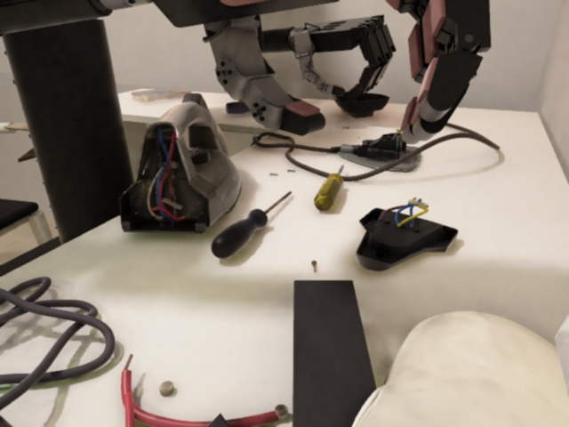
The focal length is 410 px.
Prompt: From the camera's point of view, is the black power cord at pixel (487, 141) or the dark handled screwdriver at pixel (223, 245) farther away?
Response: That would be the black power cord.

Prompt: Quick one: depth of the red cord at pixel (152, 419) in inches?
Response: Approximately 9.3 in.

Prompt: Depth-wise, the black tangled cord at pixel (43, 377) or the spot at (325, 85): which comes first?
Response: The black tangled cord at pixel (43, 377) is the nearer one.

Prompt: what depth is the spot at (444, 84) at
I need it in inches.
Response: 8.1 in, roughly.

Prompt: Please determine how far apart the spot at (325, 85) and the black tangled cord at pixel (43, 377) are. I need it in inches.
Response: Around 28.5 in.

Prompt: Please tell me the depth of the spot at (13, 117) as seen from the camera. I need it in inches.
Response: Looks like 82.5 in.

